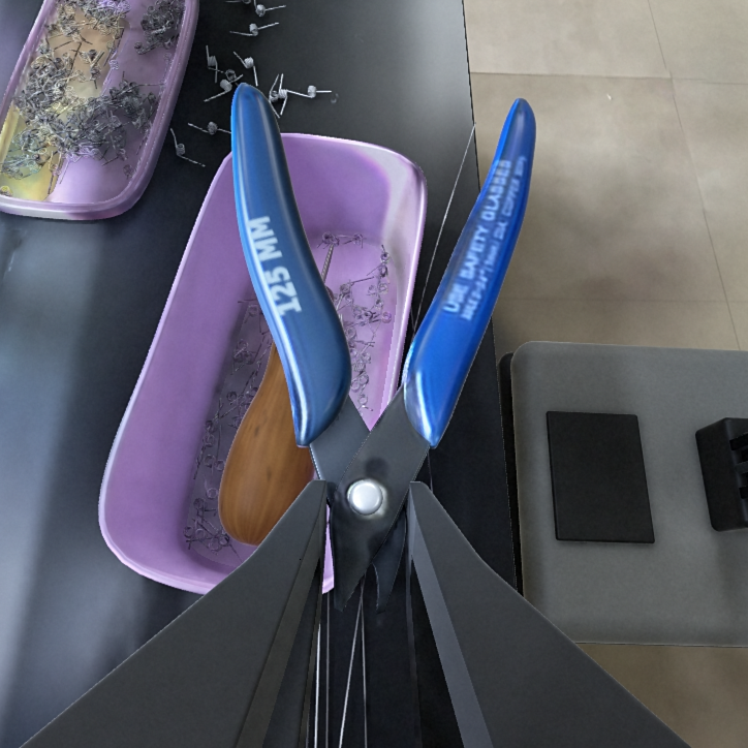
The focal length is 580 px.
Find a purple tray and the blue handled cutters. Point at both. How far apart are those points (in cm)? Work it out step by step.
Purple tray: pixel (73, 73), depth: about 26.0 cm
Blue handled cutters: pixel (377, 455), depth: about 11.6 cm
Offset in the image plane: about 20.1 cm
Depth offset = 26.0 - 11.6 = 14.4 cm
Distance = sqrt(offset in the image plane^2 + depth offset^2) = sqrt(20.1^2 + 14.4^2) = 24.7 cm
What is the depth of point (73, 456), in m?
0.202
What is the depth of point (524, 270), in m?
1.253
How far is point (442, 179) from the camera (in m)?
0.256
